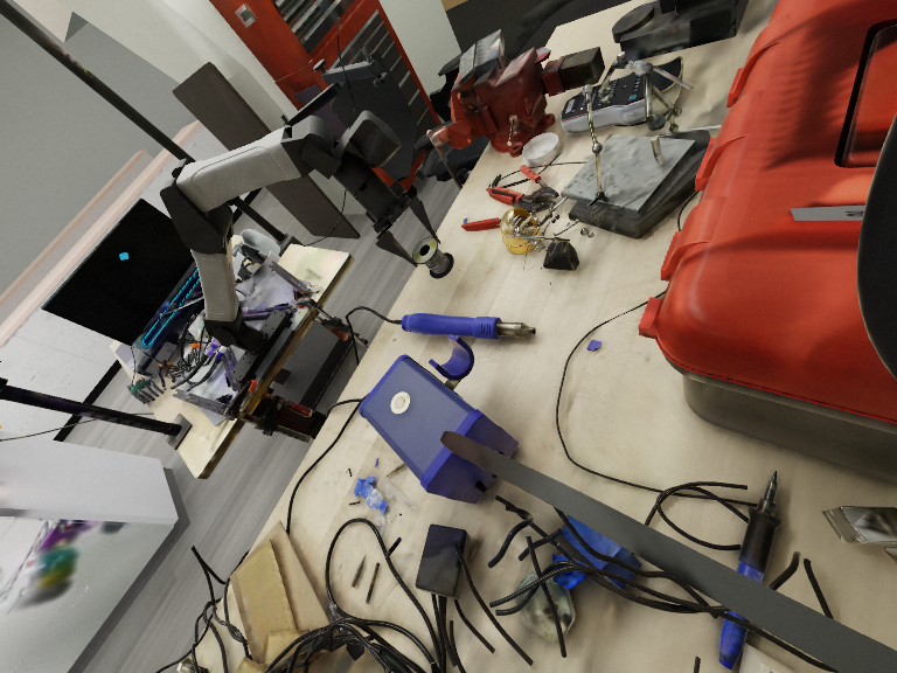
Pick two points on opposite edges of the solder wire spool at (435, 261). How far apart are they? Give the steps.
Physical size ≈ 7.5 cm
Edges: (418, 243), (447, 273)
Size in the image = sqrt((447 - 418)^2 + (273 - 243)^2) = 42 px
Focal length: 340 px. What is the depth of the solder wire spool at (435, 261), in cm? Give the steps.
Depth = focal length * physical size / size in the image = 340 * 7.5 / 42 = 60.7 cm
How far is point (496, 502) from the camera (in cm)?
43.9
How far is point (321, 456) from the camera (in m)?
0.612
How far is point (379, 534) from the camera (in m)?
0.485
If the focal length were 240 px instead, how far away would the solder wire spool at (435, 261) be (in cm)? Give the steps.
Depth = focal length * physical size / size in the image = 240 * 7.5 / 42 = 42.9 cm
